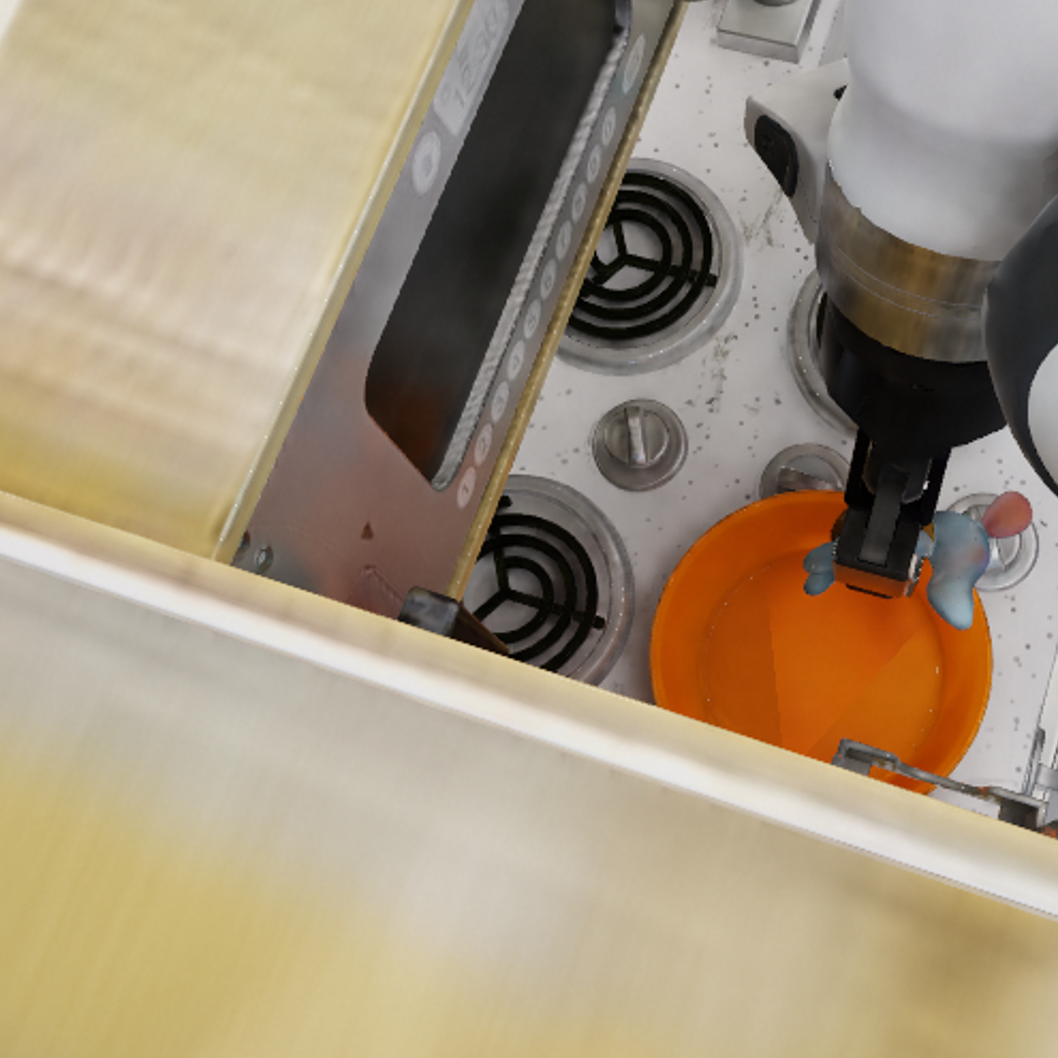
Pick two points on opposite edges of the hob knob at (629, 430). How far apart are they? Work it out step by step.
Actual size ~ 3.7 cm
Edge pixels: (613, 414), (660, 461)
Apparent size = sqrt((660 - 613)**2 + (461 - 414)**2) = 66 px
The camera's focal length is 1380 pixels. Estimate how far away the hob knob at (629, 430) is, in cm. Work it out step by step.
Distance = focal length * actual size / apparent size = 1380 * 3.7 / 66 = 77.4 cm
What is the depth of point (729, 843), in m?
0.255
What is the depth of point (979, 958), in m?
0.243
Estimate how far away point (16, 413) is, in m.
0.326
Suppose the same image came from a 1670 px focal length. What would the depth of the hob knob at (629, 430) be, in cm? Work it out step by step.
Distance = focal length * actual size / apparent size = 1670 * 3.7 / 66 = 93.6 cm
